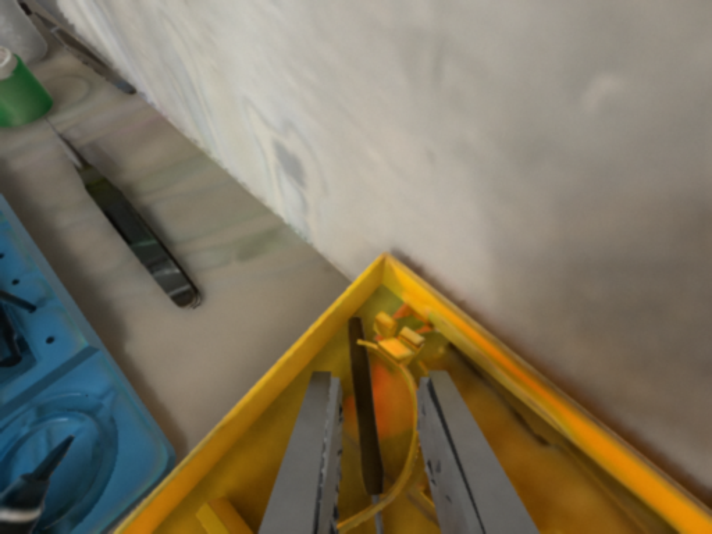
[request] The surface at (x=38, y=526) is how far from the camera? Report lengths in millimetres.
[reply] 88 millimetres
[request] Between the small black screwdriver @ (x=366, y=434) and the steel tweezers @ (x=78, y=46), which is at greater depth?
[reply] the steel tweezers
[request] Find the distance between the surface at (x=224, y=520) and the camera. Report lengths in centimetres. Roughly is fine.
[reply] 7 centimetres
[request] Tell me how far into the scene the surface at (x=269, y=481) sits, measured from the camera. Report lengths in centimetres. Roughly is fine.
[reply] 8 centimetres
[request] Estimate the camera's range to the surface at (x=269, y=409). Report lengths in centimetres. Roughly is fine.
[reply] 8 centimetres
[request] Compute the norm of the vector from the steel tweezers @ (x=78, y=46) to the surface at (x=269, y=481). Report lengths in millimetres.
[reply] 266 millimetres
